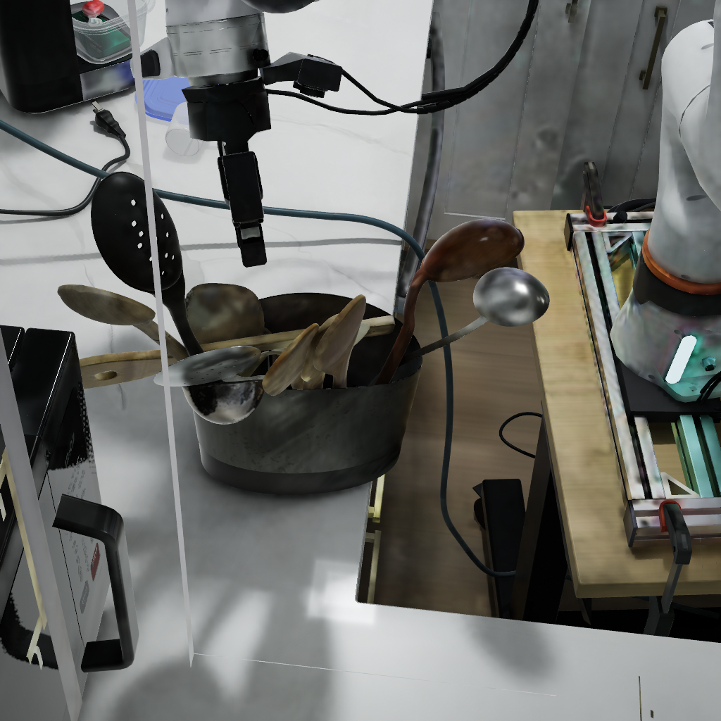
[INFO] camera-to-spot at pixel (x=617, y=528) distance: 146.8 cm
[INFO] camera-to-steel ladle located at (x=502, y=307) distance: 106.6 cm
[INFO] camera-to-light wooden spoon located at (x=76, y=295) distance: 99.6 cm
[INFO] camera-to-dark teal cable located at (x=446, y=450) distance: 173.9 cm
